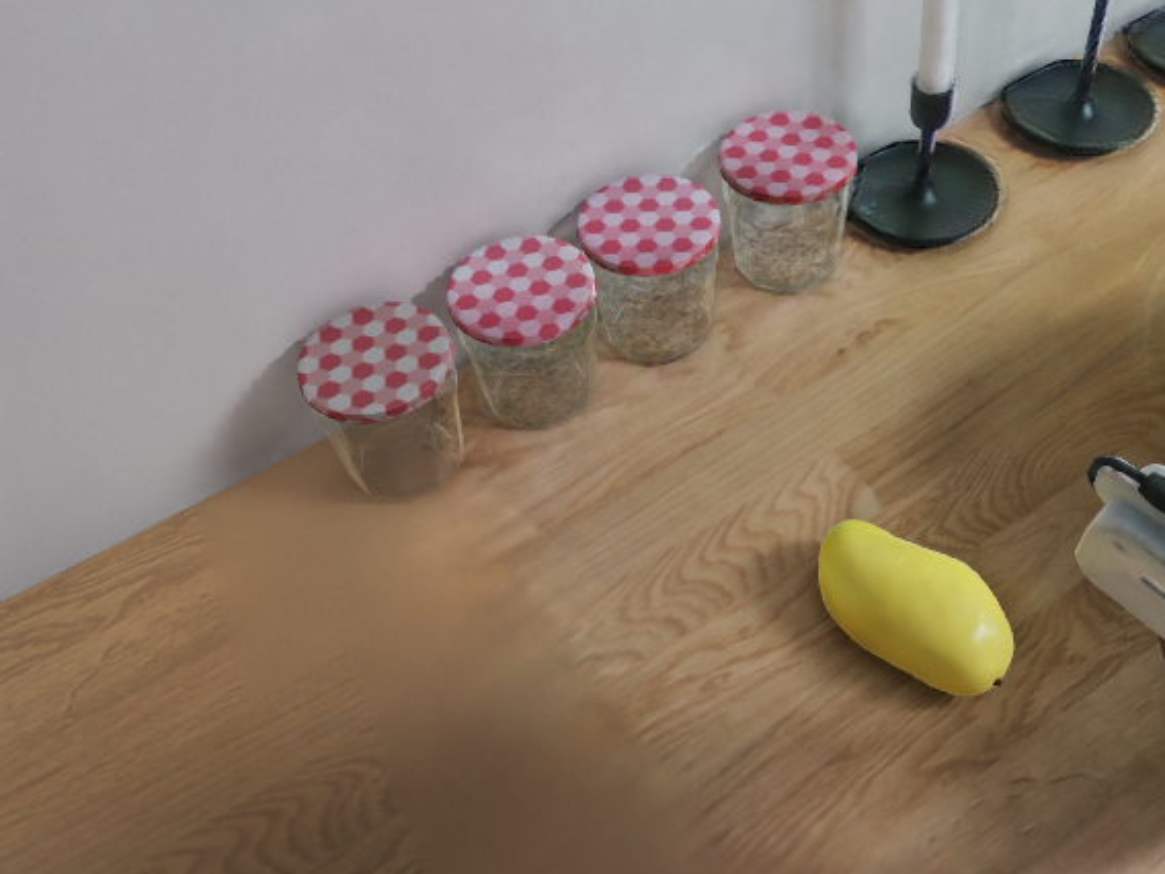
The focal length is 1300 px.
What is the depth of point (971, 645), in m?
0.650
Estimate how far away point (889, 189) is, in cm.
94.0
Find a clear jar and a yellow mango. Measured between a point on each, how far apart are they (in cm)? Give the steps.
Clear jar: at (794, 236), depth ≈ 84.1 cm
Yellow mango: at (919, 626), depth ≈ 65.8 cm
Difference across the image ≈ 22.4 cm
Depth difference = 84.1 − 65.8 = 18.3 cm
Straight-line distance = √(difference across the image² + depth difference²) = √(22.4² + 18.3²) = 28.9 cm
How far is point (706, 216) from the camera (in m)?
0.803
